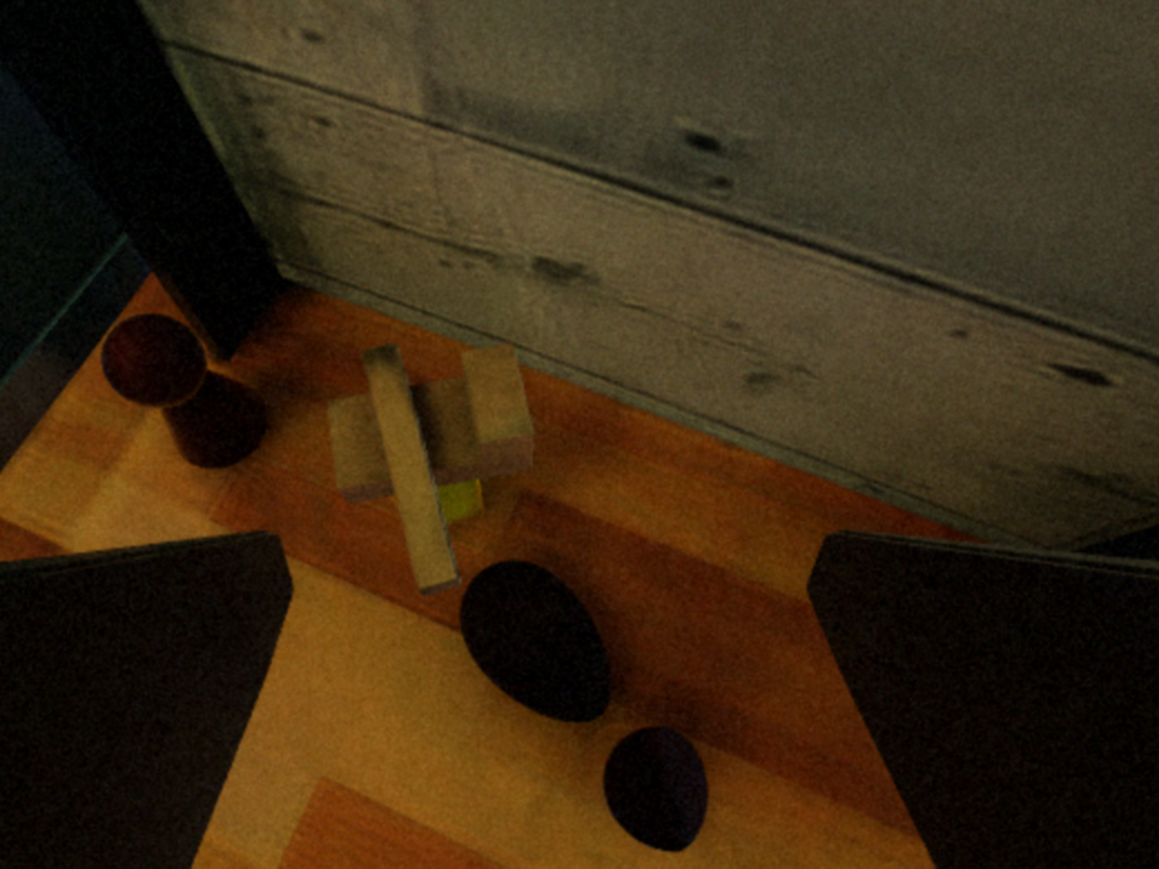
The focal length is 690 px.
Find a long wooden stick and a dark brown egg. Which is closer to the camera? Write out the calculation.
Long wooden stick: at (388, 384), depth ≈ 19.5 cm
Dark brown egg: at (498, 609), depth ≈ 21.7 cm
Compare the depths: 19.5 < 21.7
Closer to the camera: long wooden stick
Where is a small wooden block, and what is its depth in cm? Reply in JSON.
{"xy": [491, 415], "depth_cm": 18.7}
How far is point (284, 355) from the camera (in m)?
0.297
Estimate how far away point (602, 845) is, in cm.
22.5
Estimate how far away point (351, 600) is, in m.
0.256
